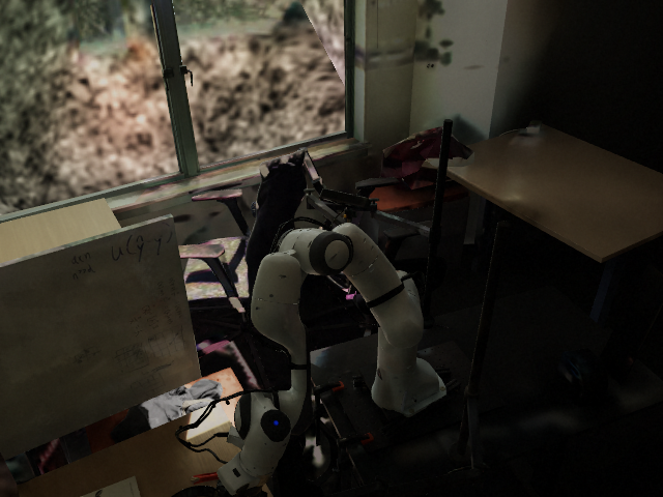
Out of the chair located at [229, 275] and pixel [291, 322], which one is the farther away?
The chair located at [229, 275].
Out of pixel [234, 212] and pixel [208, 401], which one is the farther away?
Pixel [234, 212].
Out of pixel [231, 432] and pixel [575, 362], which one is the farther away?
Pixel [575, 362].
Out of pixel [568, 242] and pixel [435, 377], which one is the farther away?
Pixel [568, 242].
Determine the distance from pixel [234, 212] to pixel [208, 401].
Approx. 4 ft.
